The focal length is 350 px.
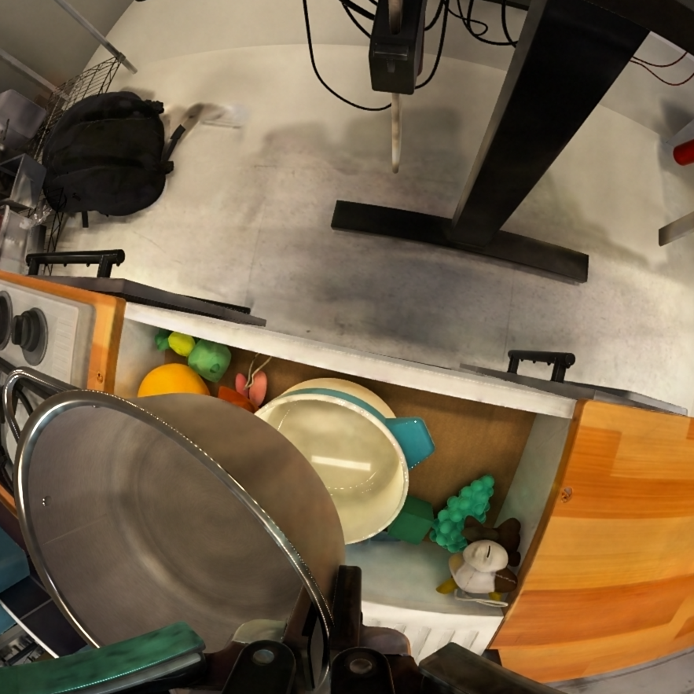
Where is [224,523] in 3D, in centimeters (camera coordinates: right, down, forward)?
(-5.3, 7.6, 13.3)

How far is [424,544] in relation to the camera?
283 mm

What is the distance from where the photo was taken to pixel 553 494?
7.13 inches

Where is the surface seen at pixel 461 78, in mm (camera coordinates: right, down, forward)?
(313, -743, 733)

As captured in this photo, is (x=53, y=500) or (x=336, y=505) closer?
(x=53, y=500)

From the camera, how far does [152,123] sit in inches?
30.75

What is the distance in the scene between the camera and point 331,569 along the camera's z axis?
8.8 centimetres

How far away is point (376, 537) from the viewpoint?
0.276 meters

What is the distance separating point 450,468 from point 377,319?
518 millimetres

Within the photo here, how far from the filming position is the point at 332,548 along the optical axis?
9.5 centimetres

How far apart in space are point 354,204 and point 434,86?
44.2 centimetres

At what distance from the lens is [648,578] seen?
15.9 centimetres

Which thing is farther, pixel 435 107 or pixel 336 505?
pixel 435 107

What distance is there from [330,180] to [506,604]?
2.792 feet

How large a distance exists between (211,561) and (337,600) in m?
0.091

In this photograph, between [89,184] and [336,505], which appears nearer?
[336,505]

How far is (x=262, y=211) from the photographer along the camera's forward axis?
2.643 ft
